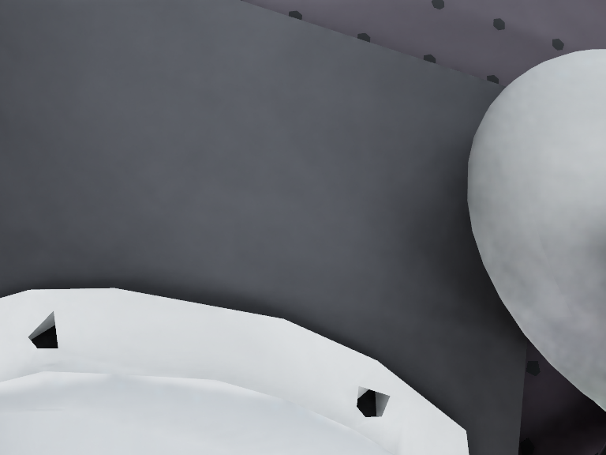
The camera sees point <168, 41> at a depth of 21.0 centimeters.
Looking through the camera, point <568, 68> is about 17.7 centimeters away.
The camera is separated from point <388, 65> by 22.6 centimeters.
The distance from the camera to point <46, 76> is 19.9 centimeters.
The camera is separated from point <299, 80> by 21.7 centimeters.
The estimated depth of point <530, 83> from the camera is 17.7 centimeters.
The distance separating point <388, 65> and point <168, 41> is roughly 6.6 centimeters.
